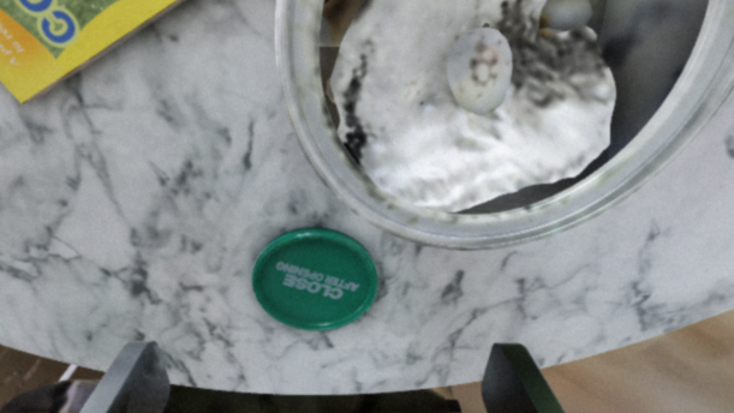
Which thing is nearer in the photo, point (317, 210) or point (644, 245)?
point (317, 210)

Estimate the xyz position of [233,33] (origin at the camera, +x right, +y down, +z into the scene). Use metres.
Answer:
(-0.067, -0.085, 0.168)

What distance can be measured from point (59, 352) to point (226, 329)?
0.142 m

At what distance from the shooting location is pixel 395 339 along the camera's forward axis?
281mm

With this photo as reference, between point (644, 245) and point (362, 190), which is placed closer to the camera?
point (362, 190)

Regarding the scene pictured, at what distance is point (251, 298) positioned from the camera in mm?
250

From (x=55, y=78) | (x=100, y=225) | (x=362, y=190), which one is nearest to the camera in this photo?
(x=362, y=190)

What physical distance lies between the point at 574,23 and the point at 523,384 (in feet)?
0.291

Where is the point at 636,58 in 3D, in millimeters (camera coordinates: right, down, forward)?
(64, -35, 92)

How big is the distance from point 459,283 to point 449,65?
0.197 metres

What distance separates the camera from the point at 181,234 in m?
0.220

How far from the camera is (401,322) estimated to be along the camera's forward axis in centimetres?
27.2

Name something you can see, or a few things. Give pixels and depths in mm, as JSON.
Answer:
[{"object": "green lid", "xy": [316, 262], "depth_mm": 233}]

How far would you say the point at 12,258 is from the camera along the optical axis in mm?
217

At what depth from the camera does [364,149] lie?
0.099m

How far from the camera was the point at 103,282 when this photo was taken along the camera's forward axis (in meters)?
0.233

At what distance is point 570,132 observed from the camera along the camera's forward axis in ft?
0.290

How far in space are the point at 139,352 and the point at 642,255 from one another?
0.975 ft
